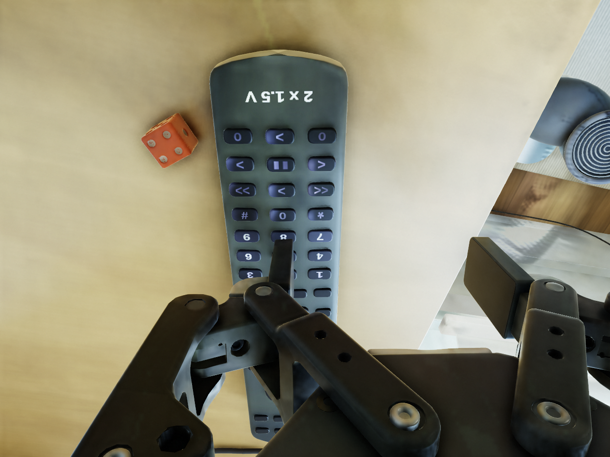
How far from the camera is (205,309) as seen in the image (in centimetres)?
11.0

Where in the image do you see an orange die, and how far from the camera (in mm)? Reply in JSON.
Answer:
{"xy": [169, 149], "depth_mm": 158}

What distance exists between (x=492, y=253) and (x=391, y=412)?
0.307 ft

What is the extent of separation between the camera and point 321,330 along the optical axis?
0.308 ft

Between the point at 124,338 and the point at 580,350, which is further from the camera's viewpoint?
the point at 124,338

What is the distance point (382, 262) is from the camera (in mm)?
205

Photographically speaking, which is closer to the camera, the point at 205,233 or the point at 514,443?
the point at 514,443

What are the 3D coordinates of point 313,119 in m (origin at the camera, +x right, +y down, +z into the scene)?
(0.003, -0.038, 0.144)

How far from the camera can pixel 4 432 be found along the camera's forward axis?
0.915 ft

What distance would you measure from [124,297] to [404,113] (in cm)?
16.7

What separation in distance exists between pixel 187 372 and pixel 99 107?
0.395 feet

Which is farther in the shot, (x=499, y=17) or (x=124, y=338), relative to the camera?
(x=124, y=338)

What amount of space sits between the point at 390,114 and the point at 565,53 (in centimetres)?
6.7

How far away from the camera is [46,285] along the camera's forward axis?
212mm

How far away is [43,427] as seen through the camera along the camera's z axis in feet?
0.906

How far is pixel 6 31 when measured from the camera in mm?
149

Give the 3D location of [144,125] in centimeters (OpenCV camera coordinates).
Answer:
(-6.6, -4.2, 16.8)

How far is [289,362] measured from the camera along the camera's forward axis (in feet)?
0.319
